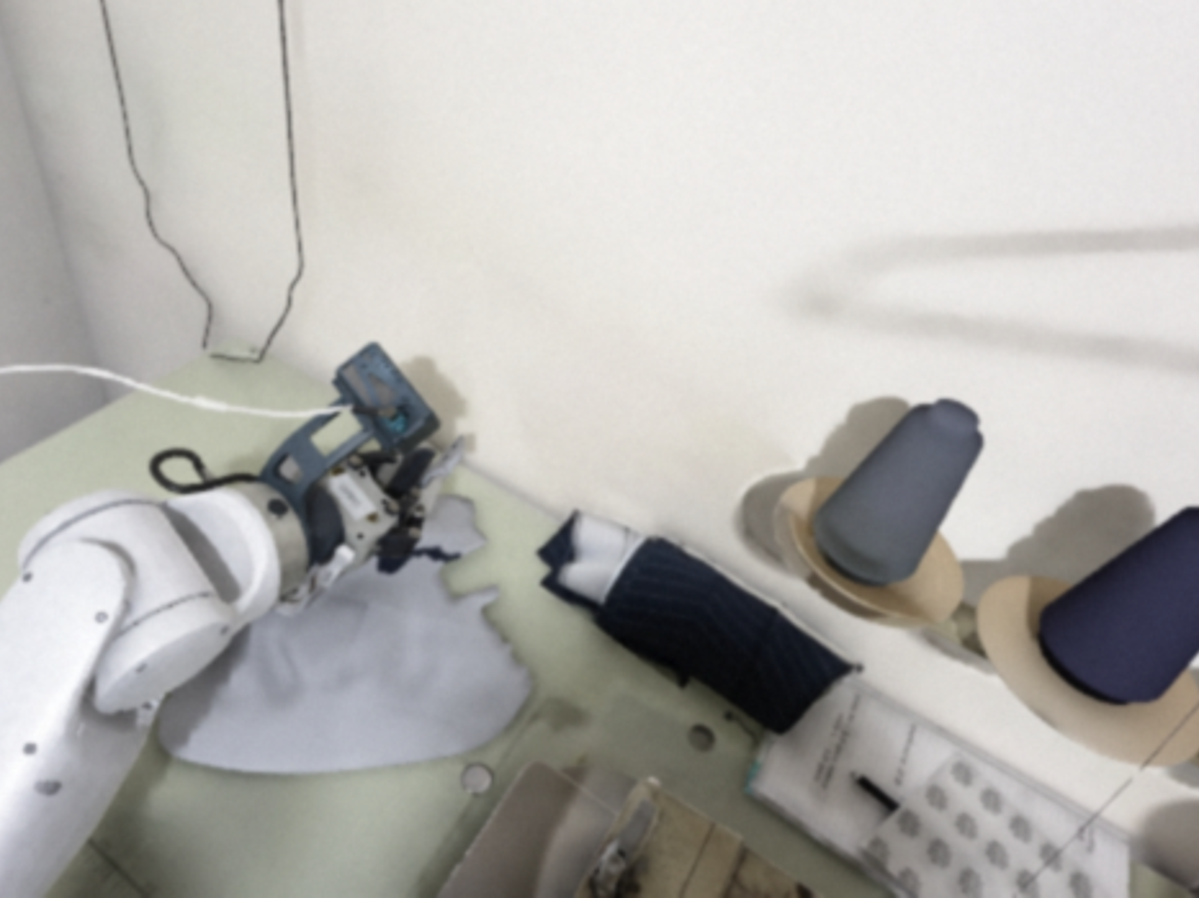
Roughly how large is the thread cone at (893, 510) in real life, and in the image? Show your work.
True size ≈ 13.5 cm
Edges: (836, 573), (977, 418)
Size in the image = √((977 - 836)² + (573 - 418)²) = 210 px
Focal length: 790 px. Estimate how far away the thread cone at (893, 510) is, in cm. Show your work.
Depth = focal length × true size / size in the image = 790 × 13.5 / 210 = 50.8 cm
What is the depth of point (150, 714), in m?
0.439
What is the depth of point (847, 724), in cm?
72.0
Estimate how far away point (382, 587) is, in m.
0.761
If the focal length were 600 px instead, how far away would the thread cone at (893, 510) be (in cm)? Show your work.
Depth = focal length × true size / size in the image = 600 × 13.5 / 210 = 38.6 cm
